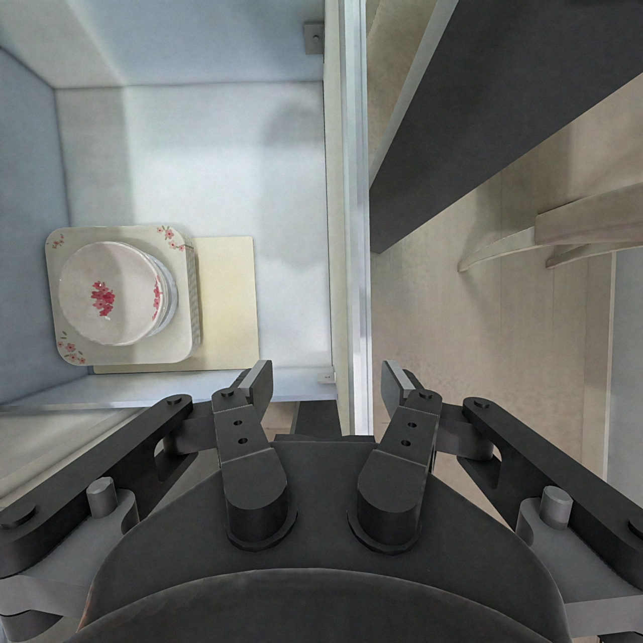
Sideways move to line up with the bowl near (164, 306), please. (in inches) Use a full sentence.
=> The off-center distance of the bowl near (164, 306) from the gripper centerline is 10.1 inches to the left.
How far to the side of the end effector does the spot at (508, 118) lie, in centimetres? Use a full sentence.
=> To be in line with the spot at (508, 118), the fingertips should slide 17.2 centimetres to the right.
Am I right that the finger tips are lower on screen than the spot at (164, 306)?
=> Yes.
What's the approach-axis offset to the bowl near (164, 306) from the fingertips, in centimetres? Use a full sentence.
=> The axial distance from the jaws to the bowl near (164, 306) is 26.8 centimetres.
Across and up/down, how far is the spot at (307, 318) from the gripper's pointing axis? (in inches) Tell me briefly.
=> Move 1.7 inches to the left and 1.9 inches down.
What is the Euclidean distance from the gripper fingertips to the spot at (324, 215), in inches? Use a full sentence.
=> The gap between the jaw tips and the spot at (324, 215) is about 17.1 inches.
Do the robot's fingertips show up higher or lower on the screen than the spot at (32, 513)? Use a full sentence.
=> The robot's fingertips are higher in the photo.
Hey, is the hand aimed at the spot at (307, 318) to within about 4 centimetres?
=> No.
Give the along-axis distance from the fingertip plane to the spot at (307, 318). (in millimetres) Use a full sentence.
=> The remaining forward travel before the fingers are even with the spot at (307, 318) is 382 millimetres.
